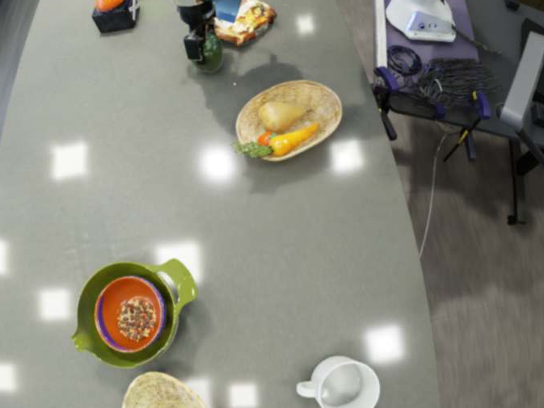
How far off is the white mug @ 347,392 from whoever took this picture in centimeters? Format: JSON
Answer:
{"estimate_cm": 60.0}
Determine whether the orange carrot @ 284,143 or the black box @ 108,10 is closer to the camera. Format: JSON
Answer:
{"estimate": "orange carrot"}
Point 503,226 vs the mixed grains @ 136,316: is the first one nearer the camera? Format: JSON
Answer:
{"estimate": false}
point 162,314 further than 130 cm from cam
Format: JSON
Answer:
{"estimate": false}
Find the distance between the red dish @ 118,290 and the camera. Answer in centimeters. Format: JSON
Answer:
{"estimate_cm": 63.4}
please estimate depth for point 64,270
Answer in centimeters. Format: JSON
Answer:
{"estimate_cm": 68.6}
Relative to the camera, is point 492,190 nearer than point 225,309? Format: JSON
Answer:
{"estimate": false}
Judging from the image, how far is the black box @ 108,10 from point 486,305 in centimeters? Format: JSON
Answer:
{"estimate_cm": 187.8}
